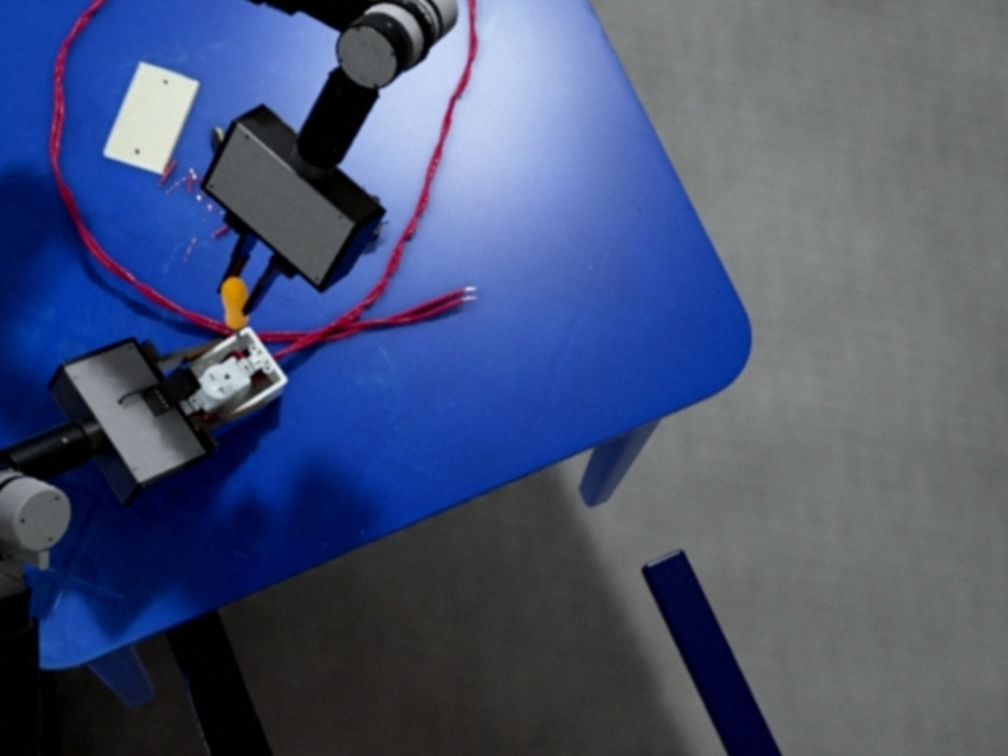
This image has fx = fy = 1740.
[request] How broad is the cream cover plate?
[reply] 0.07 m.
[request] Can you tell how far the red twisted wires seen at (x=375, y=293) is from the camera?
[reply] 1.80 m.
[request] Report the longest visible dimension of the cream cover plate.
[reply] 0.11 m.
